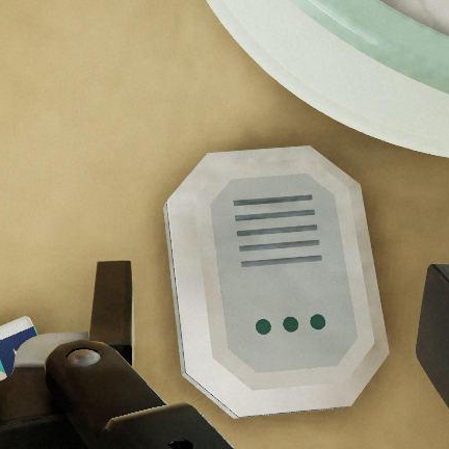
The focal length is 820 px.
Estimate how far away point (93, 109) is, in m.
0.210
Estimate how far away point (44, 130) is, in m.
0.208
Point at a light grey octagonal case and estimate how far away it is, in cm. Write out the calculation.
Pixel: (244, 332)
Endpoints: (261, 148), (291, 412)
Size in pixels = √((291 - 261)² + (412 - 148)²) = 266 px
Real size ≈ 5.9 cm
Distance = focal length · real size / size in pixels = 820 · 5.9 / 266 = 18.2 cm
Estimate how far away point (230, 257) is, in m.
0.180
